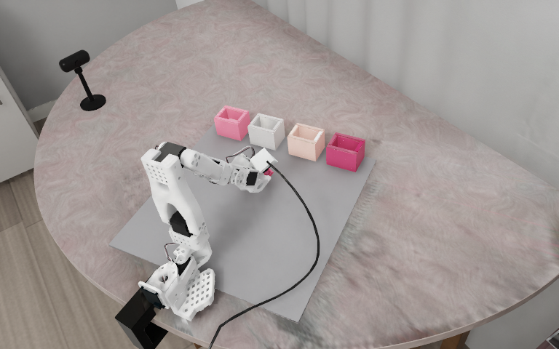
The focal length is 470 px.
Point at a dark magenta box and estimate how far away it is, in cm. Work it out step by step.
Position in the image: (339, 150)
Opposite edges: (341, 168), (349, 135)
Apparent span = √((349 − 341)² + (168 − 135)²) = 34 px
Physical span ≈ 6.8 cm
Depth = focal length × physical span / apparent span = 470 × 6.8 / 34 = 94.0 cm
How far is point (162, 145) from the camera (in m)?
0.642
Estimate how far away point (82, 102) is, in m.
1.176
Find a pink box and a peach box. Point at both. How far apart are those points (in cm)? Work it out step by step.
Pink box: pixel (224, 121), depth ≈ 100.4 cm
Peach box: pixel (298, 142), depth ≈ 94.2 cm
Offset in the image plane ≈ 16.5 cm
Depth offset = 100.4 − 94.2 = 6.2 cm
Distance = √(offset in the image plane² + depth offset²) = √(16.5² + 6.2²) = 17.6 cm
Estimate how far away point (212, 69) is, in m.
1.246
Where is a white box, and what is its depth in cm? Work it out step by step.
Position in the image: (273, 130)
Opposite edges: (247, 126), (285, 136)
Apparent span = √((285 − 247)² + (136 − 126)²) = 39 px
Physical span ≈ 8.7 cm
Depth = focal length × physical span / apparent span = 470 × 8.7 / 39 = 104.8 cm
